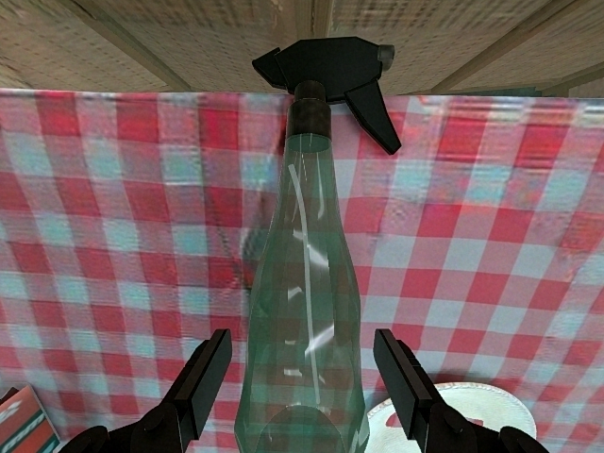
Question: Check whether the distance from the camera to the green spray bottle at (319, 276) exceeds 60 mm. True or false?
Answer: True

Question: Need to know if the spot at (421, 48) is further from the camera than the spot at (366, 84). True or false?
Answer: True

Question: Please give distance of the spot at (366, 84) from the spot at (206, 8). Give it in millimetres.
Answer: 445 mm

Question: What is the distance between the camera and the spot at (206, 8)? Give it in millimetres.
Answer: 336 mm

Question: The spot at (70, 68) is how far from the camera? Give it in millimetres.
Answer: 545 mm

Question: What's the distance to the spot at (128, 8) from the camera position? Give it in millimetres.
Answer: 380 mm

Question: Could you estimate how far the spot at (118, 87) is from the camera? Give it in millimetres.
Answer: 659 mm

